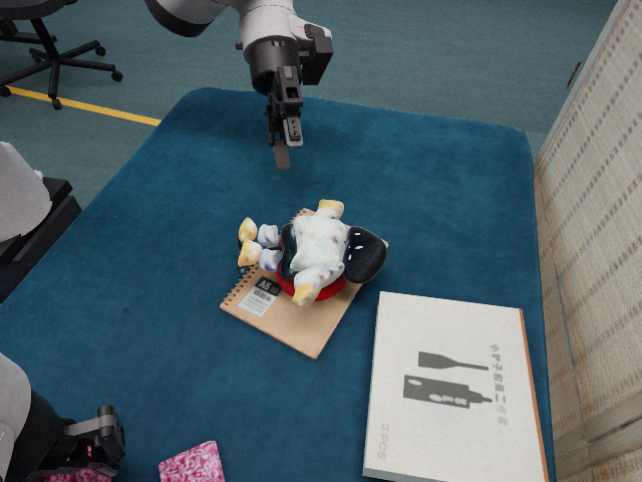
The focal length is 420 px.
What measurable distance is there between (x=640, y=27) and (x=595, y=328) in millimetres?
384

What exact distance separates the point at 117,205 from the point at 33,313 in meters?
0.207

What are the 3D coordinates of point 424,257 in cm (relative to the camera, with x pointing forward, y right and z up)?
(60.5, 15.1, -2.4)

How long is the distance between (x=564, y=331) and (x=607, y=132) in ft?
0.971

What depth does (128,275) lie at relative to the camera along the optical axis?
589 mm

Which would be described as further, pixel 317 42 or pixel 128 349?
pixel 317 42

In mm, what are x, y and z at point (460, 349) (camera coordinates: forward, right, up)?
(471, 159, -123)

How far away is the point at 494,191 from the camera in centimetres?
69.3

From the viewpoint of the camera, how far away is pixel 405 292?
22.31 inches

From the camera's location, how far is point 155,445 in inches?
17.54

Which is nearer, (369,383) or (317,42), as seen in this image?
(369,383)

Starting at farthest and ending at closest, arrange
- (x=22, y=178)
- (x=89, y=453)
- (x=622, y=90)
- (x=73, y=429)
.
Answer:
(x=22, y=178) → (x=622, y=90) → (x=89, y=453) → (x=73, y=429)

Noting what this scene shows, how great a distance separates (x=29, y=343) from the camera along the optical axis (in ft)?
1.714

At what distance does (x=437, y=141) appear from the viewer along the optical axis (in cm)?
78.2

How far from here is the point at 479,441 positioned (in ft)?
1.344

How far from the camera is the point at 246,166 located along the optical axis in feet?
2.426

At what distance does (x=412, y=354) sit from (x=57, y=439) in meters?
0.339

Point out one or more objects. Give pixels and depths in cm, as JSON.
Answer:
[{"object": "white cardboard box", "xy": [445, 400], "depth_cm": 43.6}, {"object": "brown spiral notebook", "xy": [309, 332], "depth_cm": 52.4}]
